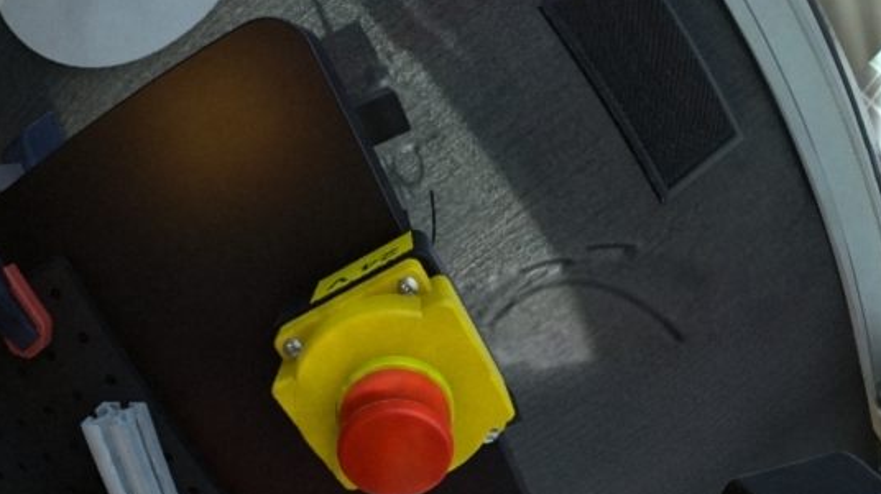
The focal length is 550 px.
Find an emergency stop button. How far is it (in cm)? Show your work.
Location: (365, 337)
Endpoints: (297, 427), (478, 327)
Span in pixels = √((478 - 297)² + (427 - 327)²) = 207 px
True span ≈ 7.3 cm
Distance = focal length × true span / span in pixels = 550 × 7.3 / 207 = 19.4 cm
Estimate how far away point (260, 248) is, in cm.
23.6
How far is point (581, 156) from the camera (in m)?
1.027
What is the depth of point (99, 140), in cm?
22.3
